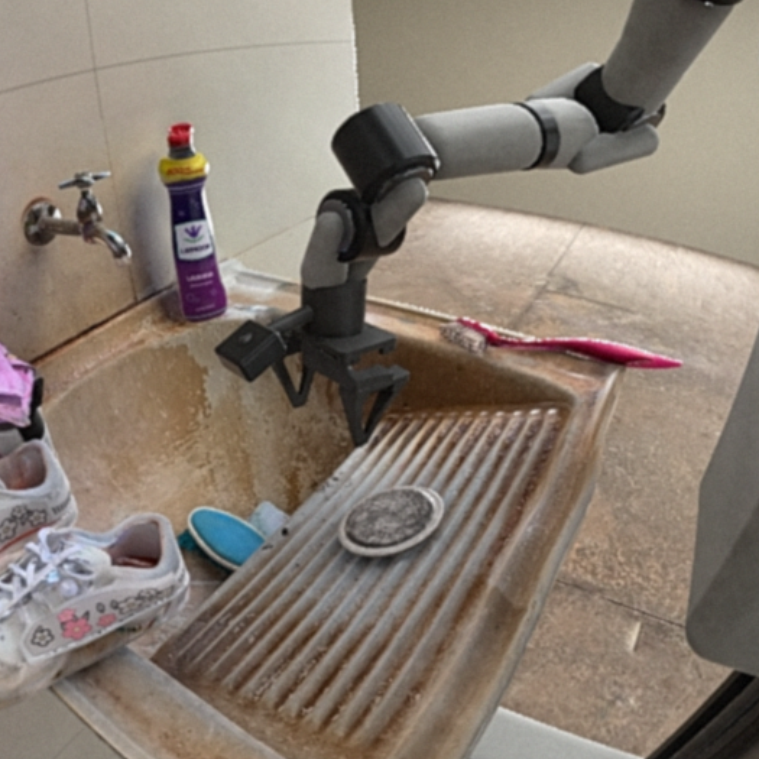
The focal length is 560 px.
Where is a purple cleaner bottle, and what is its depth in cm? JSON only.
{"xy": [194, 213], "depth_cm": 64.9}
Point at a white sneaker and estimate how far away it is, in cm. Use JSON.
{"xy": [75, 577], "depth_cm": 29.0}
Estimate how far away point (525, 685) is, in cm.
112.9
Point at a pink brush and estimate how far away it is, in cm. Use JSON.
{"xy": [581, 346], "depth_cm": 58.8}
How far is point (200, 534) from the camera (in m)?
0.649
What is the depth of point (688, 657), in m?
1.113
